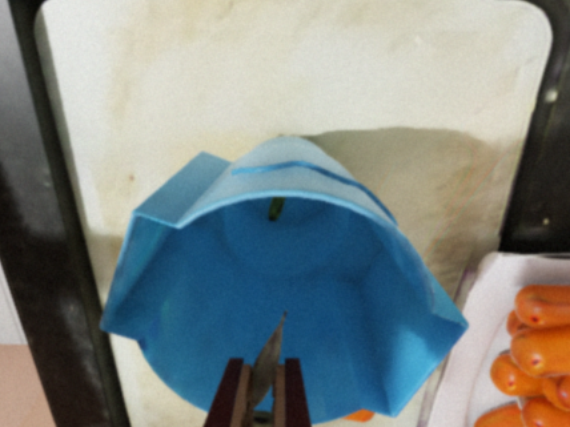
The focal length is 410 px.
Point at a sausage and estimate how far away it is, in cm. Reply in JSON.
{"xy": [569, 307], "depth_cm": 23.1}
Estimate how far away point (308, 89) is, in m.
0.21
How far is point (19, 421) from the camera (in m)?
1.39
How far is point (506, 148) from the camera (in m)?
0.22
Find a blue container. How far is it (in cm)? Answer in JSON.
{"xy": [370, 326], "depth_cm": 17.5}
